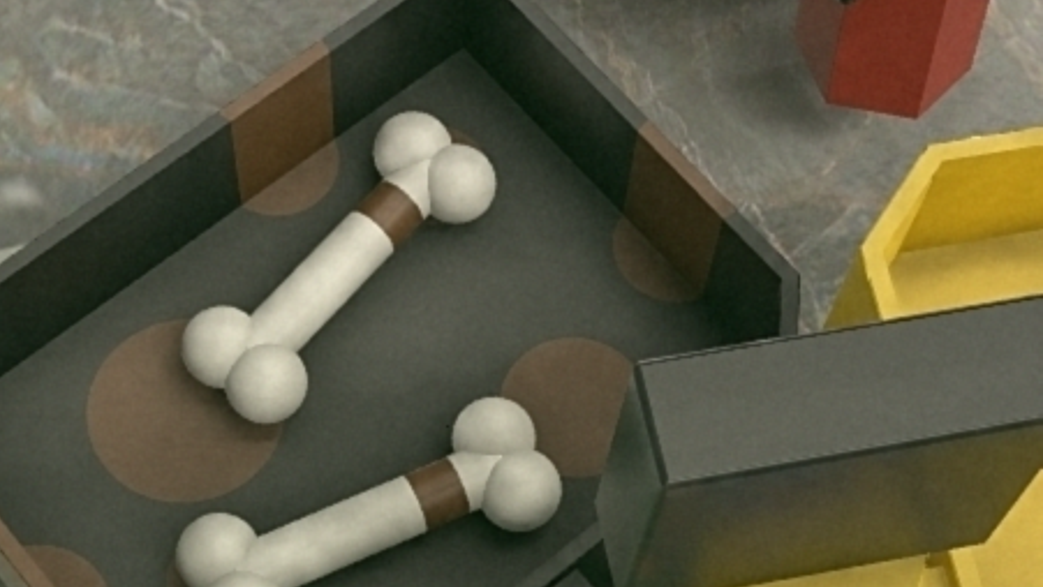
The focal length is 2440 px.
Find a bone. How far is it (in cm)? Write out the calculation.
Location: (422, 167)
Endpoints: (222, 388), (450, 145)
Apparent size = √((450 - 222)² + (388 - 145)²) = 333 px
True size ≈ 5.9 cm
Depth = focal length × true size / apparent size = 2440 × 5.9 / 333 = 43.2 cm
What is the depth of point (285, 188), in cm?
43.7
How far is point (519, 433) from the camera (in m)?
0.405
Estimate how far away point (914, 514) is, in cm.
26.3
